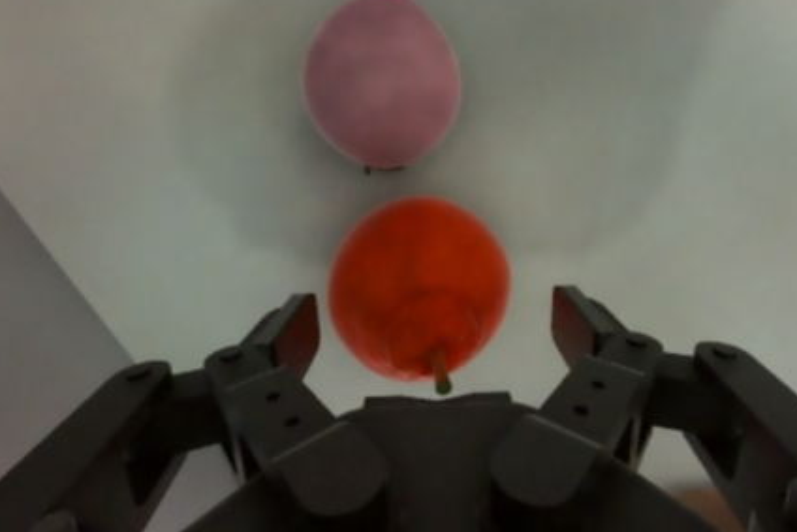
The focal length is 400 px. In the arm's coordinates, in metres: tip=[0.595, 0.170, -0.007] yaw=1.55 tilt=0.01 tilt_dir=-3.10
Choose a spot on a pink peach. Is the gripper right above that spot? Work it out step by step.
Pink peach: at (365, 98)
Where the gripper would land: (434, 255)
Error right in the image ~ -0.023 m
Error up in the image ~ 0.076 m
Image right, in the arm's axes = (cos(yaw), sin(yaw)) = (cos(1.55), sin(1.55)) = (0.021, 1.000)
Image up, in the arm's axes = (-sin(yaw), cos(yaw)) = (-1.000, 0.021)
Move = error right * image right + error up * image up = -0.023 * (0.021, 1.000) + 0.076 * (-1.000, 0.021) = (-0.076, -0.021) m
New position = tip + move = (0.595, 0.170) + (-0.076, -0.021) = (0.519, 0.149) m
Length of the move = sqrt((-0.076)**2 + (-0.021)**2) = 0.079 m
Lined up (within 0.02 m)? 0.079 >= 0.02, so no
